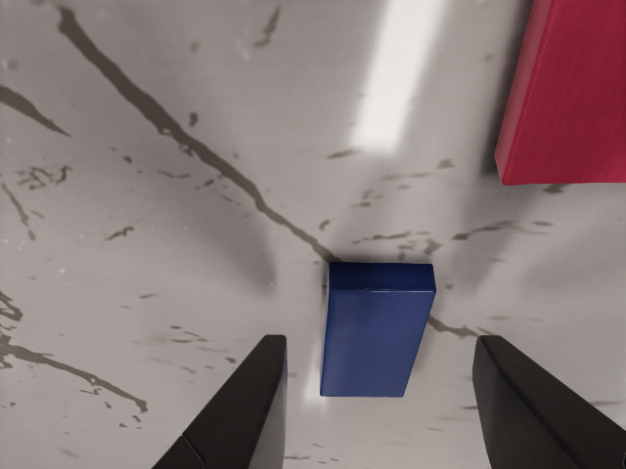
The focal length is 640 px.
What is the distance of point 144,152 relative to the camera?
9.8 centimetres

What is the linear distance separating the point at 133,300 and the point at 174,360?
0.025 metres

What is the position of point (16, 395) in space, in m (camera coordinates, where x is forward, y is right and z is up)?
(0.161, -0.075, -0.040)

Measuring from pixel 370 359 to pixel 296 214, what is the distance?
4.2 cm

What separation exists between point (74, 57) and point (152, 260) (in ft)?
0.145

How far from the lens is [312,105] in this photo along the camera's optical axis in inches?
3.60

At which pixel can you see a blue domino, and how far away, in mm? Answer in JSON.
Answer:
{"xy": [362, 323], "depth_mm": 125}

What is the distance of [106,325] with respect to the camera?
0.136 meters

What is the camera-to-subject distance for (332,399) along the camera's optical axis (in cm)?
16.3

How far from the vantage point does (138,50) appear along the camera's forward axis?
8.5 centimetres

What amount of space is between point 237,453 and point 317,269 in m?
0.045

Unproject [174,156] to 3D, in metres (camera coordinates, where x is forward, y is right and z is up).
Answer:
(0.099, -0.021, 0.012)

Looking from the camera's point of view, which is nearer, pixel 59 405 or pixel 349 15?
pixel 349 15

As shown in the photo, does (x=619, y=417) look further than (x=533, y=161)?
Yes

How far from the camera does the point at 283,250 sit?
0.117 m

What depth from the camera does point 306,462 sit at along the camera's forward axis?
0.196 m

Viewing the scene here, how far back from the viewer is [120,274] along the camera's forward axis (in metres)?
0.122

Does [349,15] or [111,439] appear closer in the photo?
[349,15]
